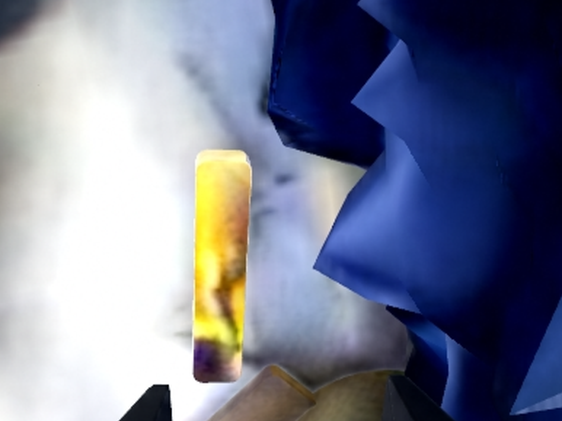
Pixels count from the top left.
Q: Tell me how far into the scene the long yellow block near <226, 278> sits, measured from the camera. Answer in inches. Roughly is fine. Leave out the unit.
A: 9
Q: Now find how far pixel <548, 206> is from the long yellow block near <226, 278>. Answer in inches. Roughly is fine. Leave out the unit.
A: 6
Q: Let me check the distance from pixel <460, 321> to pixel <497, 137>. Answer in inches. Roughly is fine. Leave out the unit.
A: 1
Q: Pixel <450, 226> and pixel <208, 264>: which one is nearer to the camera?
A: pixel <450, 226>
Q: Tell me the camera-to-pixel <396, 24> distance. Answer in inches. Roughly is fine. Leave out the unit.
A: 3
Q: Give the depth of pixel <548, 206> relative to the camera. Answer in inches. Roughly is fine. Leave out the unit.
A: 3
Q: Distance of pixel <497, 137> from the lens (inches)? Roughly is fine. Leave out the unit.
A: 4
